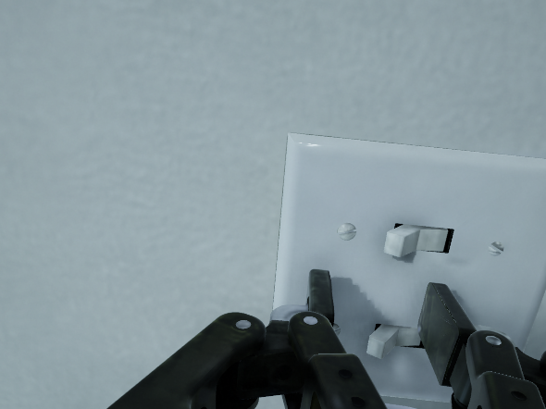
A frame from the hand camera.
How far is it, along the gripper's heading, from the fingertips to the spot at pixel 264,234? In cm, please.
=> 1.8 cm
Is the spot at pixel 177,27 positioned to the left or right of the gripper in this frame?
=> left
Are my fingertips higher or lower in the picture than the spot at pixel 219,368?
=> higher
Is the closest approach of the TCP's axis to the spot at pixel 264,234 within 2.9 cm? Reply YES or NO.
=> NO
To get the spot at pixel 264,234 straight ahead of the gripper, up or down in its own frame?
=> up
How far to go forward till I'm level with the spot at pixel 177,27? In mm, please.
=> 20 mm
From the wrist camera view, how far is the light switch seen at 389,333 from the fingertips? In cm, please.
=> 2.3 cm
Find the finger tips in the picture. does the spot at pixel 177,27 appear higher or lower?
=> higher
